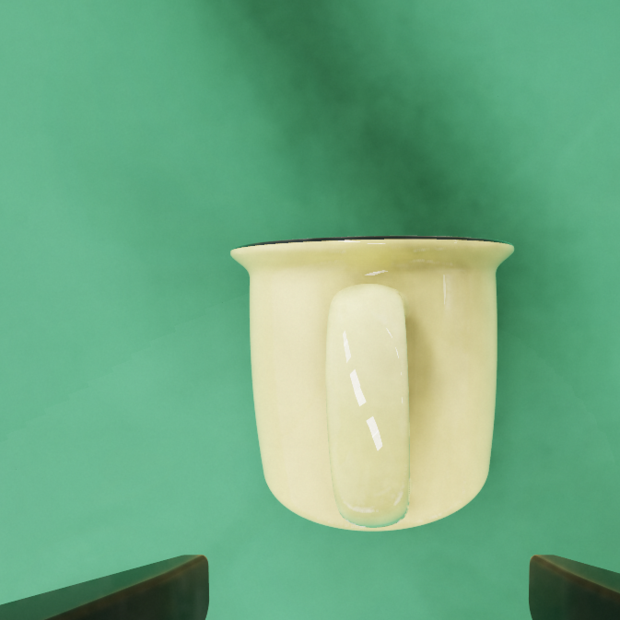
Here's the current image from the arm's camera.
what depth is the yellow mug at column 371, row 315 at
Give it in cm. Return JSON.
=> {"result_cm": 7.8}
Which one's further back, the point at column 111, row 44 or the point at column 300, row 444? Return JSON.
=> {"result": "point at column 111, row 44"}
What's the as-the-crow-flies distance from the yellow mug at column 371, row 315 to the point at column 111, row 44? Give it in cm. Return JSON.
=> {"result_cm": 20.9}
